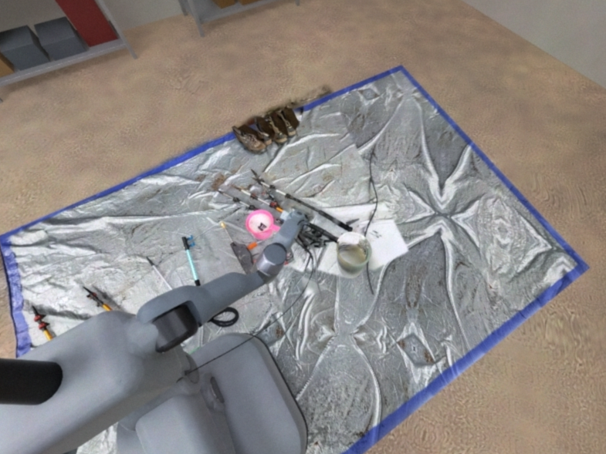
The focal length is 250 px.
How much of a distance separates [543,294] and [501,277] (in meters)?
0.23

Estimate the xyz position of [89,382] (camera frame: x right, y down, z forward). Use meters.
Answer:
(-0.405, 0.302, 0.504)

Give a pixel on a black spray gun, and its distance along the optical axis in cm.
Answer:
(238, 250), 143.0 cm

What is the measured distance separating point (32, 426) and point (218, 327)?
0.82 meters

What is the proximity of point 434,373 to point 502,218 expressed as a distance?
103.5 cm

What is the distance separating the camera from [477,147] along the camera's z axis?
174.6cm

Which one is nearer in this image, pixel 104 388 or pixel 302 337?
pixel 104 388

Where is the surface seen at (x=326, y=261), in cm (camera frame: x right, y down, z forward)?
(14.6, 19.9, 141.5)

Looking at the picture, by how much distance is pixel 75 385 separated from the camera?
50.3 cm

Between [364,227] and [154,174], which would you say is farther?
[154,174]

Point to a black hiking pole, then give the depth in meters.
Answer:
(344, 226), 1.476 meters

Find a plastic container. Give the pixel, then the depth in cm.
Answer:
(350,261), 140.4 cm

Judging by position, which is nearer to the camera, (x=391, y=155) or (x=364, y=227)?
(x=364, y=227)

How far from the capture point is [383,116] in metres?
1.93

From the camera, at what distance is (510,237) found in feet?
4.65

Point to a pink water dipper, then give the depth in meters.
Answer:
(252, 219), 1.459 meters

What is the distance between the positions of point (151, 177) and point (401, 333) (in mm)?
1778

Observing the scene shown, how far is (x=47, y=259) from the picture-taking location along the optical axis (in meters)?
1.51

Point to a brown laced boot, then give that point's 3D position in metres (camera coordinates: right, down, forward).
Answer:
[251, 139], at (-0.328, -0.580, 1.763)

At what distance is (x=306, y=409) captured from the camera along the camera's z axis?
109.5 centimetres

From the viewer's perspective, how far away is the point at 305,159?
176.2 cm

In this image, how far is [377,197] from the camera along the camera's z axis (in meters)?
1.58
